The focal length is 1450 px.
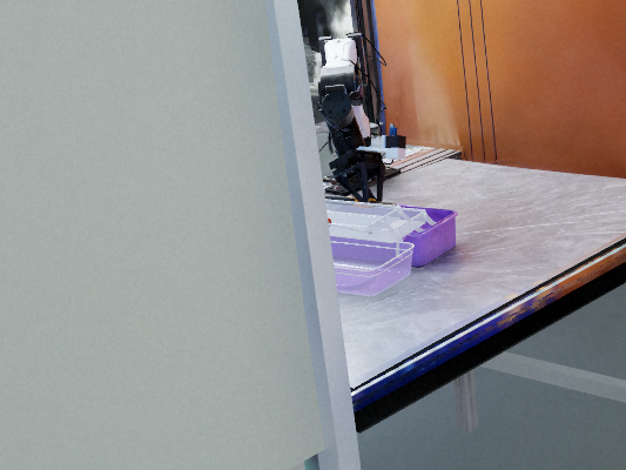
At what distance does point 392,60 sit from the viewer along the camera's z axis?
3.669m

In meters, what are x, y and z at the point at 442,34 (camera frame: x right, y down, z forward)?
(0.314, -0.487, 3.526)

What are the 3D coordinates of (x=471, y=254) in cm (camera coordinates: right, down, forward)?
(30.9, 3.8, 282.3)

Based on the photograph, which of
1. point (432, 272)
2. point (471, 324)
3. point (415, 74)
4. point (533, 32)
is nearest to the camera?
point (471, 324)

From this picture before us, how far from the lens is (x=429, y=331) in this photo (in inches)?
97.90

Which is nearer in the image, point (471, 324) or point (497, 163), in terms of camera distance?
point (471, 324)

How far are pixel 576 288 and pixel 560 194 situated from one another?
46.8 centimetres

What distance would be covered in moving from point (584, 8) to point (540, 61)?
7.26 inches

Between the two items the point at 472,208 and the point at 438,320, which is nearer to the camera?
the point at 438,320

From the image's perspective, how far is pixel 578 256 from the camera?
2.757 meters

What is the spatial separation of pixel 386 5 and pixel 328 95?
91.2cm

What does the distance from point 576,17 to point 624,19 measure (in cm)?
12.6

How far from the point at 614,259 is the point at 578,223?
15.0cm

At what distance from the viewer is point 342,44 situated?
3.035 metres

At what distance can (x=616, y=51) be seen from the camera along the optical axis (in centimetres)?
317.1

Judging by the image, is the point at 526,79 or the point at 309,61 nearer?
the point at 526,79

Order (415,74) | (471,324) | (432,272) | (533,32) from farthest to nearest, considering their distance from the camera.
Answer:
(415,74)
(533,32)
(432,272)
(471,324)

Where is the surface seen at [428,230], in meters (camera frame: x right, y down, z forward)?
(0.220, -0.008, 2.770)

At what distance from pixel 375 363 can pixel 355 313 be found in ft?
0.736

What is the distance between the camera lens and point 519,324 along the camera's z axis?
2660 mm

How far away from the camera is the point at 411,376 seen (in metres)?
2.397

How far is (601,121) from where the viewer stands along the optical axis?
3260 mm

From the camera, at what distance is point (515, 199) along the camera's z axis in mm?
3141
